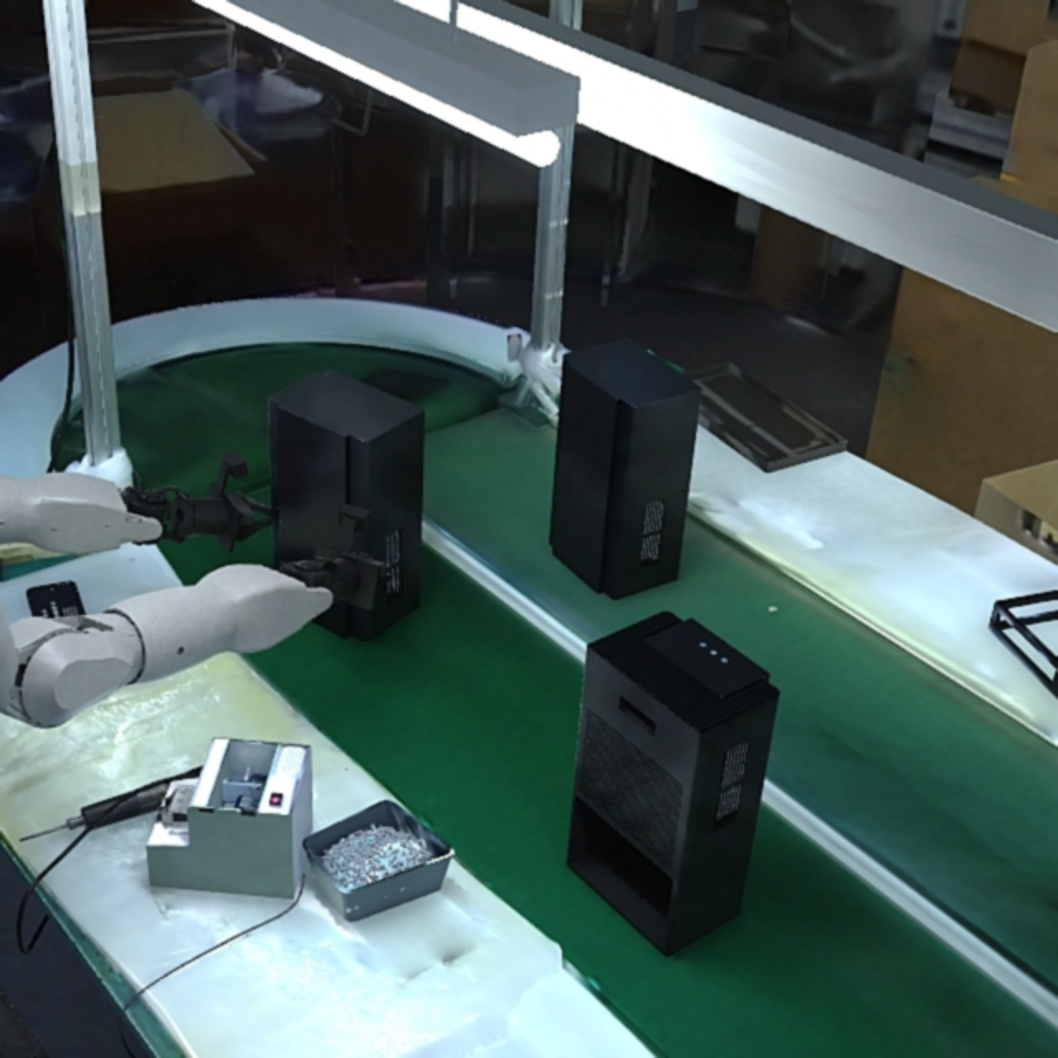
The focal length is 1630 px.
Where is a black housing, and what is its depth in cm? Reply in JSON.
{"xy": [595, 485], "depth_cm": 252.9}
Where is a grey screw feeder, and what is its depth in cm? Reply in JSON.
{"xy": [278, 800], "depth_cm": 190.4}
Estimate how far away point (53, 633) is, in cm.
182.2
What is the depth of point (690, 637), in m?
1.922
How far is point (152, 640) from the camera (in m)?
1.925
